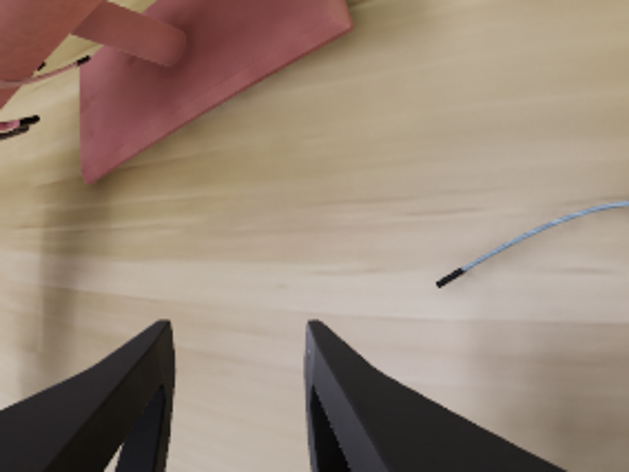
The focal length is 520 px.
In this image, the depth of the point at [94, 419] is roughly 58 millimeters.
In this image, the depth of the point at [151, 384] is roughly 87 millimeters.
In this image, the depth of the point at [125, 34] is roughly 275 millimeters.
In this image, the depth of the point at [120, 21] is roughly 269 millimeters.
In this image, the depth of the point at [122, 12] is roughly 270 millimeters.
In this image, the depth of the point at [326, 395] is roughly 83 millimeters.
